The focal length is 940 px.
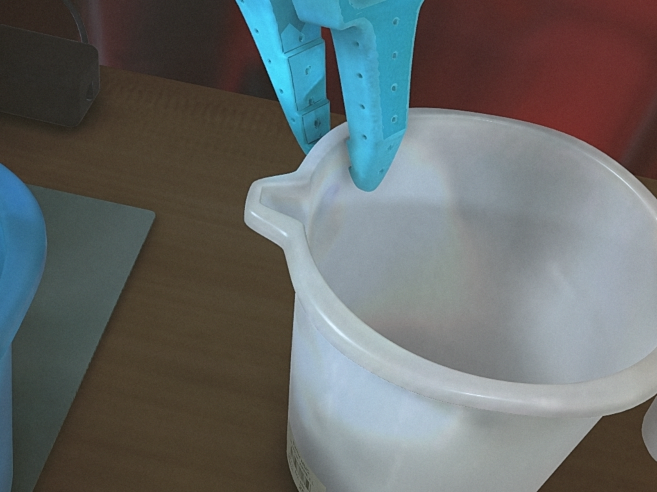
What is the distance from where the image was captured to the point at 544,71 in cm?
77.1

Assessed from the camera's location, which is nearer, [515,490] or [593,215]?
[515,490]

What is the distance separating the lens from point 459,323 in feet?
1.176

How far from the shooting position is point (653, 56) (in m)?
0.726

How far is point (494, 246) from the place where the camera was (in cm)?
33.3

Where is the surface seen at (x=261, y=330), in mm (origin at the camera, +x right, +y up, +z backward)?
(-28, -35, -387)

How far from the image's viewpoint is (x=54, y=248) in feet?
1.310

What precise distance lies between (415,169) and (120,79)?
23.4cm

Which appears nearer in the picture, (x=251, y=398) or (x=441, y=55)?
(x=251, y=398)

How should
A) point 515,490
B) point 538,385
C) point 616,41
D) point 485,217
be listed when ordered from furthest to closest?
point 616,41 → point 485,217 → point 515,490 → point 538,385

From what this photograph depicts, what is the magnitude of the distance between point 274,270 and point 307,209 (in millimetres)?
140

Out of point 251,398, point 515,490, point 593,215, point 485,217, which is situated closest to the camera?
point 515,490

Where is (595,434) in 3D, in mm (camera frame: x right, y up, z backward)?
(107, -75, -373)

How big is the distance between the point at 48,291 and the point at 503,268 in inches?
7.24

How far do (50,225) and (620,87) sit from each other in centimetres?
51.6

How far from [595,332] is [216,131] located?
237mm

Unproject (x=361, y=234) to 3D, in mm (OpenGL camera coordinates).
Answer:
(11, 4, -325)

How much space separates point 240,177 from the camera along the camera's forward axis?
451 mm

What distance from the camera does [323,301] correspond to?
0.237m

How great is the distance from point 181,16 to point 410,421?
60.6cm

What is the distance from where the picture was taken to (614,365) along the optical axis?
11.34 inches

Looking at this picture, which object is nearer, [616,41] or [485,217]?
[485,217]

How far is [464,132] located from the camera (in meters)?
0.306
